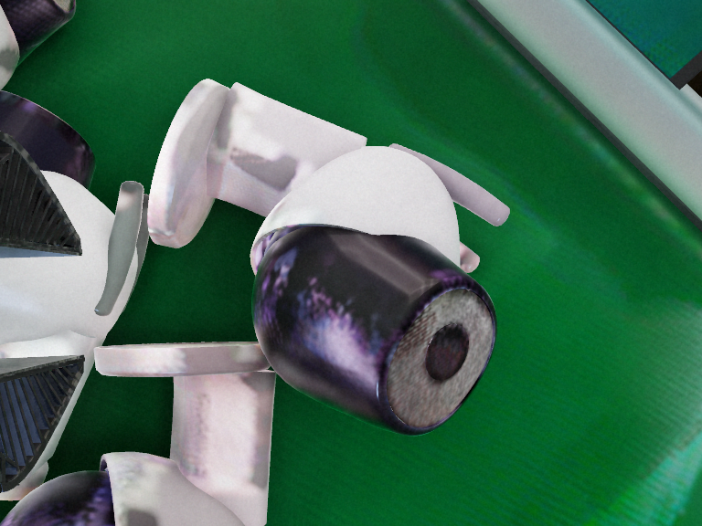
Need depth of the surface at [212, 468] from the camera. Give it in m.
It's roughly 0.296 m from the lens.
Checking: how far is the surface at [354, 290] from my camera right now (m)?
Roughly 0.256 m.
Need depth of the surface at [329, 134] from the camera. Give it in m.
The surface at [329, 134] sits about 0.315 m away.
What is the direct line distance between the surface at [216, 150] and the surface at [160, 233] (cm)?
Around 4.3 cm.
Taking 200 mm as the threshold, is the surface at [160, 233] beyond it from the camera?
yes
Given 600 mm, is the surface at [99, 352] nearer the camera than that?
yes
